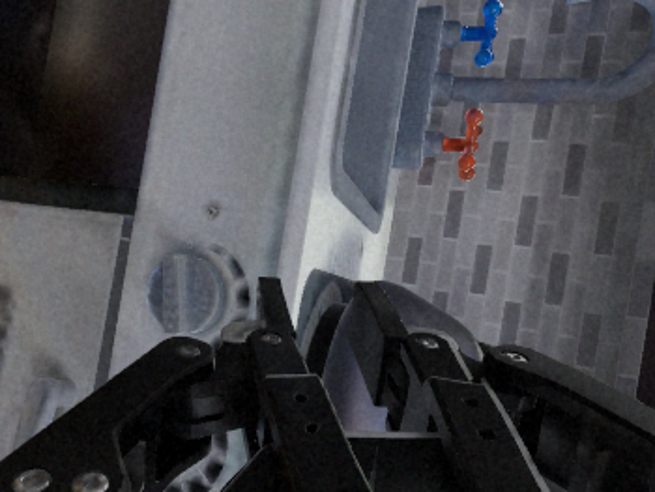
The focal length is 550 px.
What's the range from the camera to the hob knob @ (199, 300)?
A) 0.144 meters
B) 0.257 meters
B) 0.257 meters
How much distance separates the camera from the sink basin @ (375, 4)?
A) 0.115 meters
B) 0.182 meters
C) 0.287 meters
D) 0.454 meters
D) 0.454 meters
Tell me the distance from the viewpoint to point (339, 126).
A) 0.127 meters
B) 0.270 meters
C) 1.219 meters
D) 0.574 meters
B) 0.270 meters
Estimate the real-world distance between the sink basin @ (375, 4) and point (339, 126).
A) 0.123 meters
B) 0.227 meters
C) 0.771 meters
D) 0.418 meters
B) 0.227 meters
